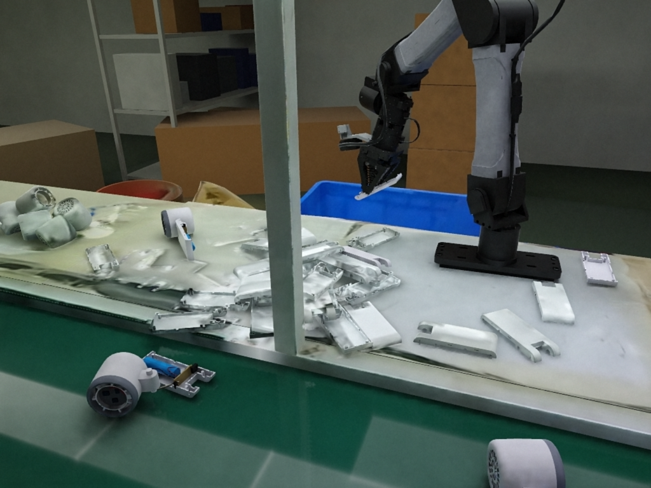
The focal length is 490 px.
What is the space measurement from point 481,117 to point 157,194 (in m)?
2.118

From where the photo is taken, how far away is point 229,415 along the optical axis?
1.833 ft

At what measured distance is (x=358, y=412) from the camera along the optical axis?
560 millimetres

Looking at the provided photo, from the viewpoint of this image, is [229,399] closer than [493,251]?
Yes

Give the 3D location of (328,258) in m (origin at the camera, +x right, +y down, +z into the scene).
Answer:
(0.006, 0.024, 0.803)

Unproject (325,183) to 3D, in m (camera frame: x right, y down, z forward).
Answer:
(0.001, -0.172, 1.401)

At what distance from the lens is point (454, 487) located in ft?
1.535

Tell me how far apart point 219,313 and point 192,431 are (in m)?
0.196

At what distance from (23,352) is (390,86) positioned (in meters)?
0.752

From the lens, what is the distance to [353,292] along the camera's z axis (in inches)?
29.43

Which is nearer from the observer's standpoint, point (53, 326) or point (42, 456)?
point (42, 456)

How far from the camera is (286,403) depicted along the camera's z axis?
22.59 inches

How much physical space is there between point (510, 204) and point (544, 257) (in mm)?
120

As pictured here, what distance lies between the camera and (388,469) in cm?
48.8

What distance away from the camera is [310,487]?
0.471 metres

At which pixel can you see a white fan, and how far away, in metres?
[110, 387], 0.545 metres

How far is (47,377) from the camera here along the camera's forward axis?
62.3cm

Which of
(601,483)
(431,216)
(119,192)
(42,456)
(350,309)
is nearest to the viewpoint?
(601,483)
